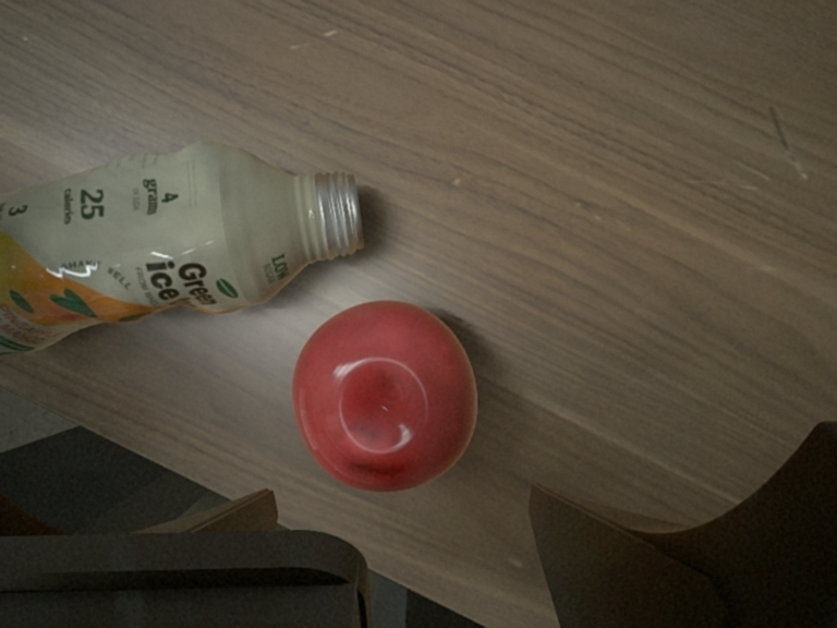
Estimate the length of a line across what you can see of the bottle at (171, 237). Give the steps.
True size: about 6.2 cm
Endpoints: (155, 153), (185, 305)
Size in the image = sqrt((185 - 155)^2 + (305 - 153)^2) = 155 px
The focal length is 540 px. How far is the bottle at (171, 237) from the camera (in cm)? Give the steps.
Depth = focal length * true size / size in the image = 540 * 6.2 / 155 = 21.6 cm
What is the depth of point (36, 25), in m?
0.263
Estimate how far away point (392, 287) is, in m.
0.264
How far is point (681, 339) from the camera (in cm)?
26.3
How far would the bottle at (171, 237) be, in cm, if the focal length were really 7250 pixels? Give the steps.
Depth = focal length * true size / size in the image = 7250 * 6.2 / 155 = 290.0 cm
